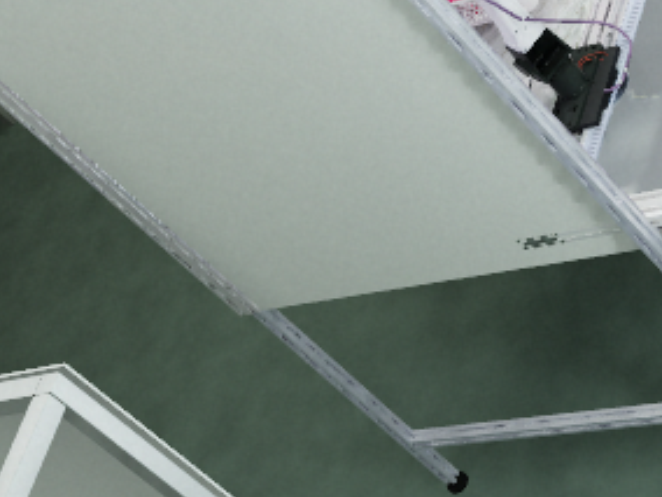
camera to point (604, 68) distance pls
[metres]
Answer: Close to 4.00 m.
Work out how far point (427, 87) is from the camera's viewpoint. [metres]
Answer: That's 3.60 m.
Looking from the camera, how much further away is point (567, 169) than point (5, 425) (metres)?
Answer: Looks like 0.80 m.
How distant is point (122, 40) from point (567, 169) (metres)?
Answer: The distance is about 0.79 m.
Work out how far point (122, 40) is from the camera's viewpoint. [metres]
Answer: Approximately 3.76 m.
